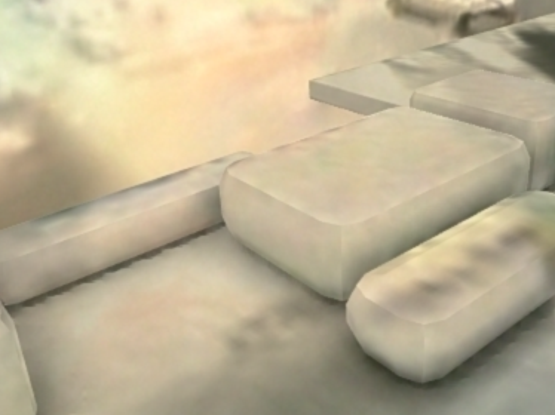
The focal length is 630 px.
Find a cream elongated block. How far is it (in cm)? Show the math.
Position in the image: (509, 260)
Opposite edges: (451, 227), (506, 330)
Size in pixels = √((506 − 451)² + (330 − 227)²) = 117 px
Real size ≈ 3.1 cm
Distance = focal length × real size / size in pixels = 630 × 3.1 / 117 = 16.7 cm
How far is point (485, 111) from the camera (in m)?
0.237
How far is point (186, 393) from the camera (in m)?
0.152
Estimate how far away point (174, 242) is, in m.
0.219
